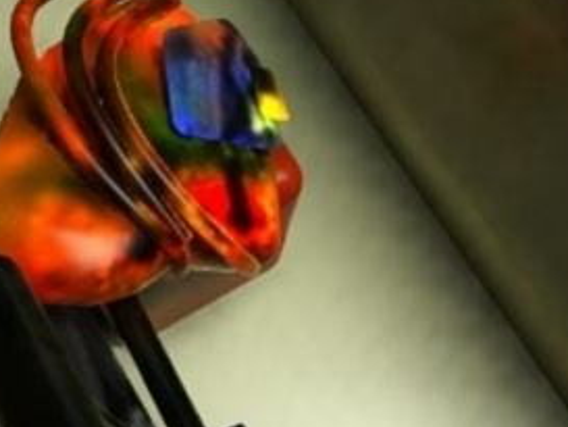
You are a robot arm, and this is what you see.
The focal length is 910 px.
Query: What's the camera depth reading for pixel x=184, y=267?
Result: The camera is 0.245m from pixel x=184, y=267.
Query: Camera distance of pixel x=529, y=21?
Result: About 0.265m from the camera.
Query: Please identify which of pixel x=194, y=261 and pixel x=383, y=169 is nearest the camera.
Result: Pretty sure it's pixel x=194, y=261.
